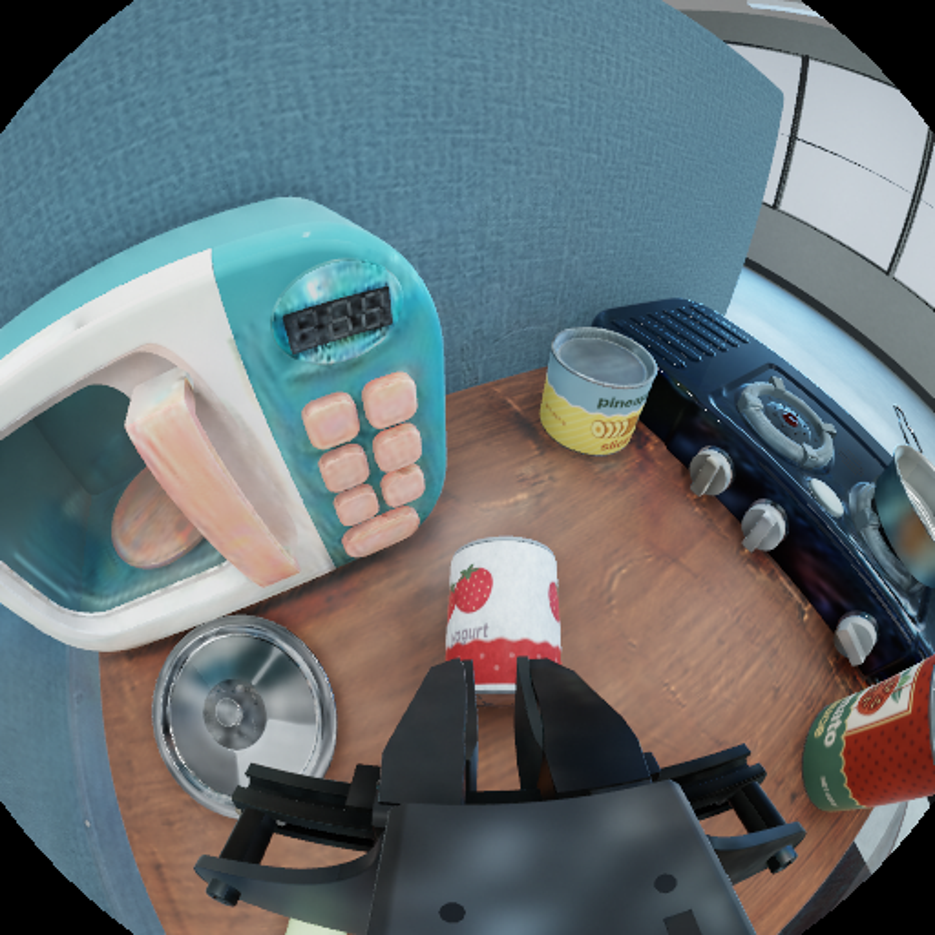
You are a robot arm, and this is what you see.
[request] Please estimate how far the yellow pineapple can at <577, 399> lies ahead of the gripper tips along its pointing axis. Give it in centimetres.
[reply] About 13.3cm, forward only.
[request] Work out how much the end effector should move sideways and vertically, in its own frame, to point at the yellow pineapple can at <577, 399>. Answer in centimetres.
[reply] You'd move 5.5cm right and 8.1cm up.
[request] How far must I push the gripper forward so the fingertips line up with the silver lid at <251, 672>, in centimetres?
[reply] Estimated 4.6cm.
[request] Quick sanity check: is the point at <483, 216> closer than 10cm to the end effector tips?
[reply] no
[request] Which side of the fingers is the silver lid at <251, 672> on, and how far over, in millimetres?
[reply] Roughly 105mm left.
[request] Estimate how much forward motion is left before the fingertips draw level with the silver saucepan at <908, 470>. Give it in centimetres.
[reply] The silver saucepan at <908, 470>: 6.3cm.
